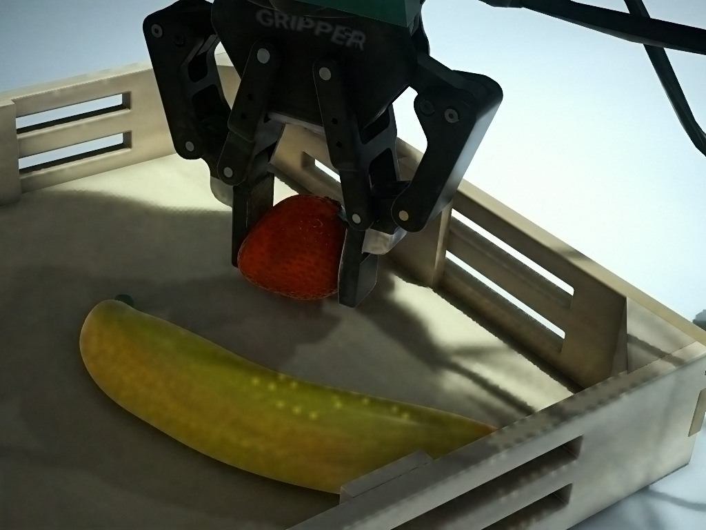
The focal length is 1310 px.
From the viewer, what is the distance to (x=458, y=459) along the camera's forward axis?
39.0cm

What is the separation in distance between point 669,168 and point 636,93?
93 mm

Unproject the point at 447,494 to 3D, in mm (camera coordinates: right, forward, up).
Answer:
(28, 387, -68)

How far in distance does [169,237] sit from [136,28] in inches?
9.95

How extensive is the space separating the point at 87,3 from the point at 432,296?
375mm

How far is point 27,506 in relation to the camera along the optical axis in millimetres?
427

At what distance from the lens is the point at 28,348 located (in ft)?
1.638

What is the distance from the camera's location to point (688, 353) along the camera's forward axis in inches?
17.57

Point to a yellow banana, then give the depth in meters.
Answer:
(176,383), 0.438 meters

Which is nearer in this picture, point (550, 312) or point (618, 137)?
point (550, 312)

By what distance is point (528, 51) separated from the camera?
31.64 inches

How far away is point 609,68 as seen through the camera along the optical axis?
0.790 metres

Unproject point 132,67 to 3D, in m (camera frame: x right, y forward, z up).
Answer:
(-0.103, 0.608, 0.091)

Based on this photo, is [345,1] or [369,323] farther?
[369,323]

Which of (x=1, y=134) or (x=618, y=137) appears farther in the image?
(x=618, y=137)

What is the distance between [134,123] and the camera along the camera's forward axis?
2.031ft

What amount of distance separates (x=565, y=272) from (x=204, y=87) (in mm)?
158

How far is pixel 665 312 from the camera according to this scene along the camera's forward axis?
1.532 ft
